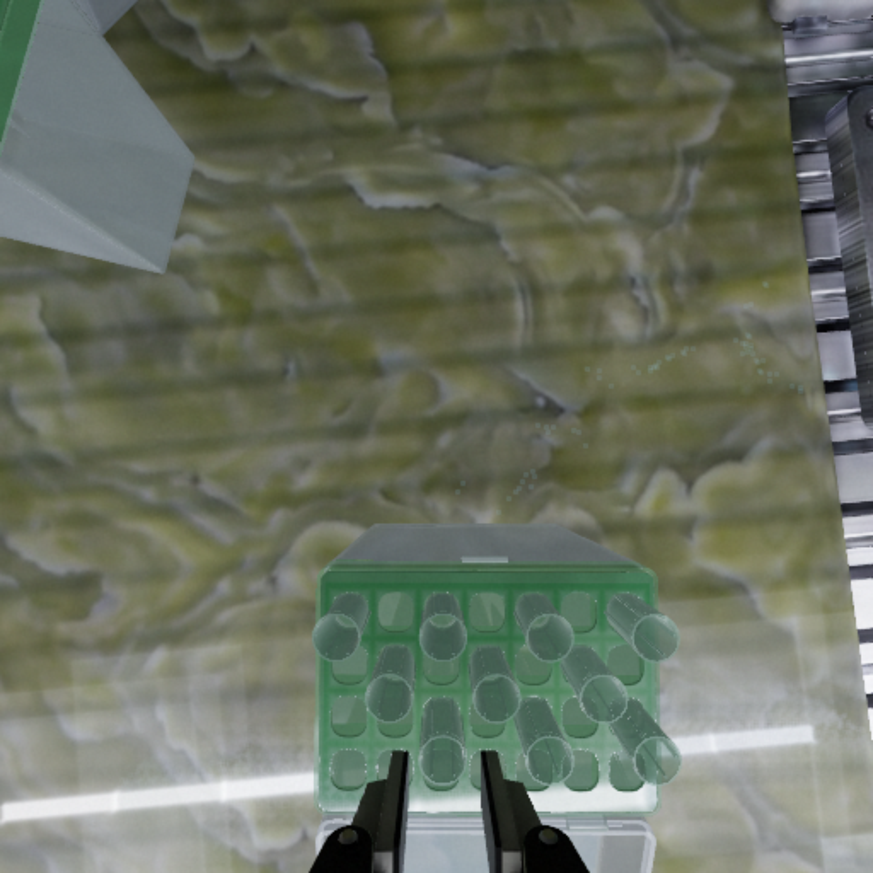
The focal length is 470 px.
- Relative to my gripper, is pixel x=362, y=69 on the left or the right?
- Left.
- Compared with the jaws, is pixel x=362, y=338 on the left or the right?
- Left.
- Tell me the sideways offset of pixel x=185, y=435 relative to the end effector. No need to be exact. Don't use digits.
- Seventeen centimetres left.
